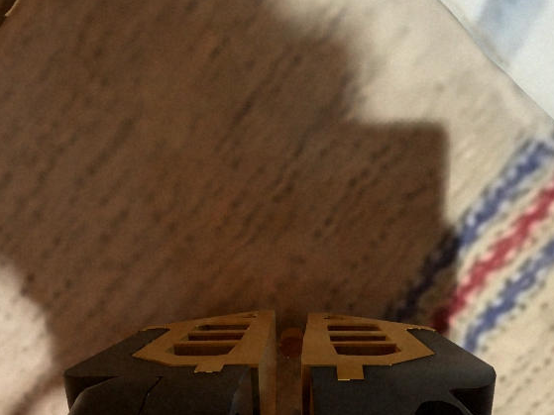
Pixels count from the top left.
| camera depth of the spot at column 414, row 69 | 129 millimeters |
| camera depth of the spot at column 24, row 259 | 148 millimeters |
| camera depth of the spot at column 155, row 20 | 130 millimeters |
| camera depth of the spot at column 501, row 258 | 141 millimeters |
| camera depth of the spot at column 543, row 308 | 144 millimeters |
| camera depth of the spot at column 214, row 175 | 139 millimeters |
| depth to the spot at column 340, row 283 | 145 millimeters |
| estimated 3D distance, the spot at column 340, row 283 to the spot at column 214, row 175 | 41 millimeters |
